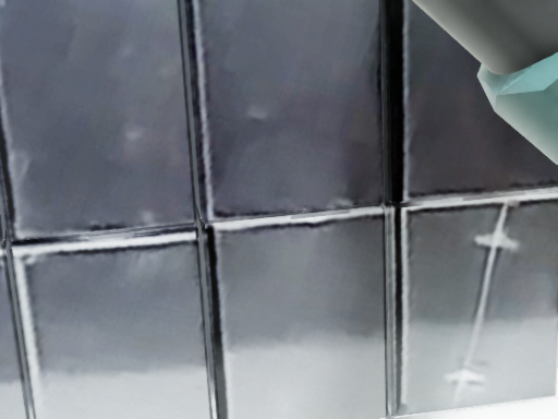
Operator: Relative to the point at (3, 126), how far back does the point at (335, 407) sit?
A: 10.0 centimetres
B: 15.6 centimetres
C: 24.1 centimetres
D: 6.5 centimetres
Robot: D
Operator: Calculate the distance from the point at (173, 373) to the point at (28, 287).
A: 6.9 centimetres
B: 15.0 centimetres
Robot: A
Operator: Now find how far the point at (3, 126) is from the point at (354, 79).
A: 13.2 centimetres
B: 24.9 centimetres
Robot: A
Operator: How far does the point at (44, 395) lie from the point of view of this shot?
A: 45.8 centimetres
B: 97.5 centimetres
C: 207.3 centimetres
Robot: A
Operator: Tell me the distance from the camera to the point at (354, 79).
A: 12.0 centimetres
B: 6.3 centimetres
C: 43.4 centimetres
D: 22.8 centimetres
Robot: C
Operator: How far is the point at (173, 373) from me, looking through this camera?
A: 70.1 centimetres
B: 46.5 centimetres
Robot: B
